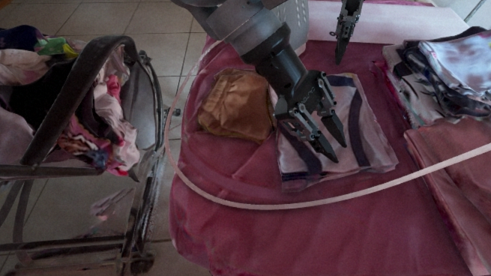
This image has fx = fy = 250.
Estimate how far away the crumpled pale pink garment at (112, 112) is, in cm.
69.9
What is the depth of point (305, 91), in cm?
31.3
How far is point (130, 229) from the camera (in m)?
0.759
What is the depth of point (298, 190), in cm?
33.4
